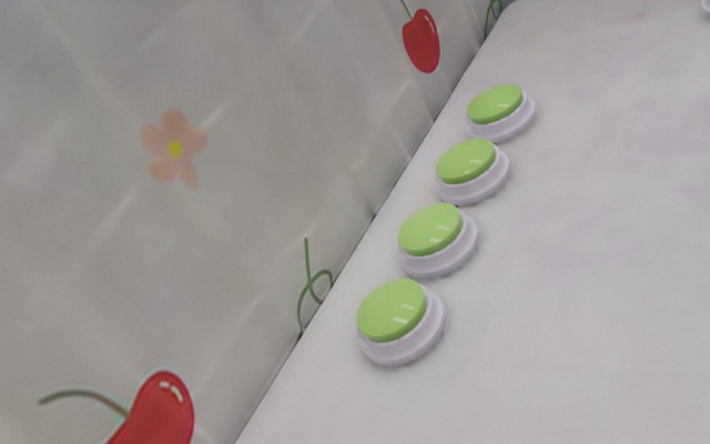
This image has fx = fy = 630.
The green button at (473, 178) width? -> 0.085 meters
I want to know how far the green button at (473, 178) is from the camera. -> 0.691 meters
